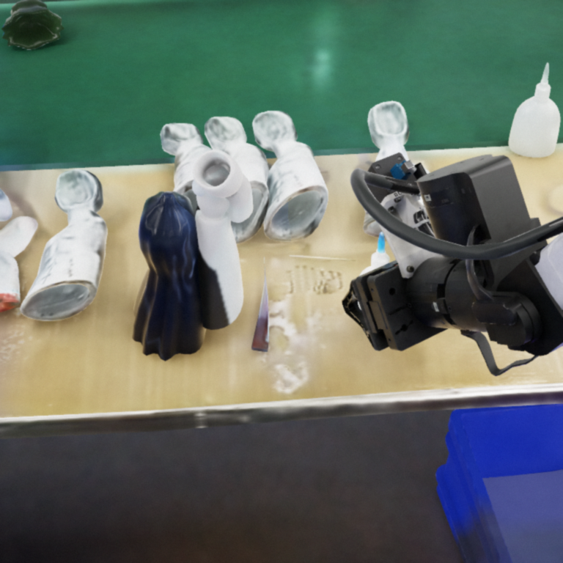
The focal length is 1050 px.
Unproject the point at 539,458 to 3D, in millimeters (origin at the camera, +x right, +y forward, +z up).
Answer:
(409, 1661, -281)

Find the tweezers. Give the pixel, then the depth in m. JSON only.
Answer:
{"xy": [258, 339], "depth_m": 0.936}

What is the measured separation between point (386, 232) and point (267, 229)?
0.208 m

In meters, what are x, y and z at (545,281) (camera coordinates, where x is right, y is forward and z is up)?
(0.165, 0.657, 0.000)

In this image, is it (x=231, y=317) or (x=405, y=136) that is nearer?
(x=231, y=317)

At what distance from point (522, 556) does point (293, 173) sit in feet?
2.684

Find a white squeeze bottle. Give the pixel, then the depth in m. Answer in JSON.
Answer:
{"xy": [531, 119], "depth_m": 1.092}

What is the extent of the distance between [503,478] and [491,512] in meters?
0.227

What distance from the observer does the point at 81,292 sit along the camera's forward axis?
3.184 feet

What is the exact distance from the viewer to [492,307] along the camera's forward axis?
68.3 centimetres

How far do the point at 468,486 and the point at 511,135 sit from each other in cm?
57.9

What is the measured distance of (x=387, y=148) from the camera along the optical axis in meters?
1.086

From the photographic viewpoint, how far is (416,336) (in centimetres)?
83.3

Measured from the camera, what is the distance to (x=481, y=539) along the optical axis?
146.3 cm

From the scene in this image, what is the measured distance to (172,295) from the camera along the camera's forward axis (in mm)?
892

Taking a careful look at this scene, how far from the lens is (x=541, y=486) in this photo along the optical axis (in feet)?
5.386

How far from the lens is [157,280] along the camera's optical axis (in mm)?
890

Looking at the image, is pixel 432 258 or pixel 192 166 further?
pixel 192 166

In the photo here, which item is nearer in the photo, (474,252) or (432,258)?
(474,252)
